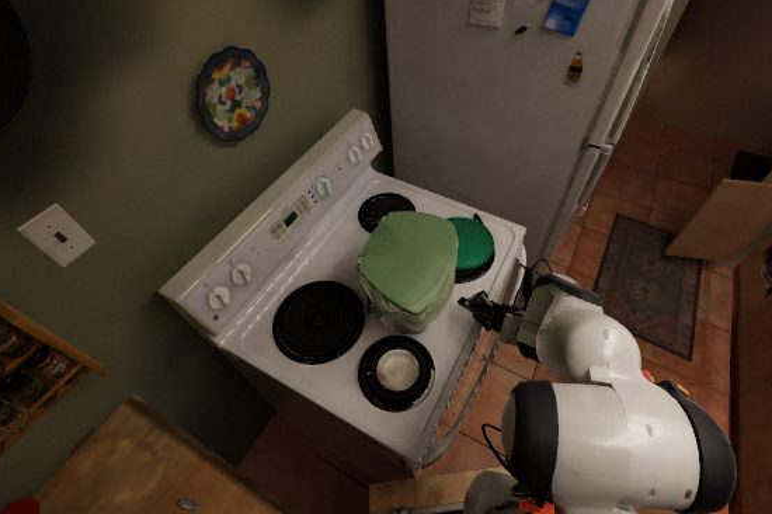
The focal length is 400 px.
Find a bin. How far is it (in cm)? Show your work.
Position in the image: (423, 247)
Edge pixels: (369, 237), (448, 277)
Apparent span = sqrt((448 - 369)^2 + (277 - 237)^2) = 89 px
Real span ≈ 21.8 cm
Depth = focal length * real span / apparent span = 400 * 21.8 / 89 = 98.0 cm
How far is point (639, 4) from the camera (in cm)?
92.1
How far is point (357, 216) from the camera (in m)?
1.317
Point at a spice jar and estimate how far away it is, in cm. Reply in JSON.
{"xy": [49, 363], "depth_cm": 71.9}
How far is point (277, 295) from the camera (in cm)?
112.9
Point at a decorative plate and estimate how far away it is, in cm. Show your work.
Position in the image: (225, 101)
Edge pixels: (233, 46), (233, 140)
Apparent span = 140 - 46 = 94 px
Real span ≈ 20.7 cm
Depth = focal length * real span / apparent span = 400 * 20.7 / 94 = 88.1 cm
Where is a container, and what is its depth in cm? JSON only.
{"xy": [416, 320], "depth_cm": 89.2}
